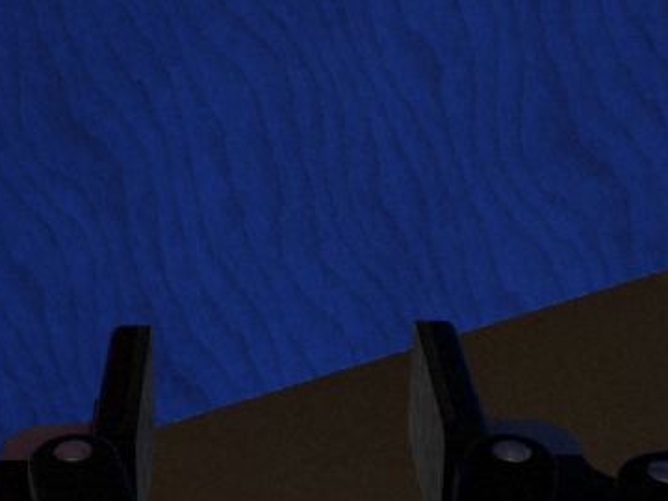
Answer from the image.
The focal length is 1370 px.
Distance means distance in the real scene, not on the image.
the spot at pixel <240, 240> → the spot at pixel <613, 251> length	8.5cm
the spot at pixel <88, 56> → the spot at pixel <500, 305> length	11.1cm
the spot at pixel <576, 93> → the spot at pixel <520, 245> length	3.6cm
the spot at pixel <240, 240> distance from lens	32.0cm
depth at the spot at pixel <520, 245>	31.6cm
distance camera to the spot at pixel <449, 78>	31.1cm
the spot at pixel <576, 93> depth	31.0cm
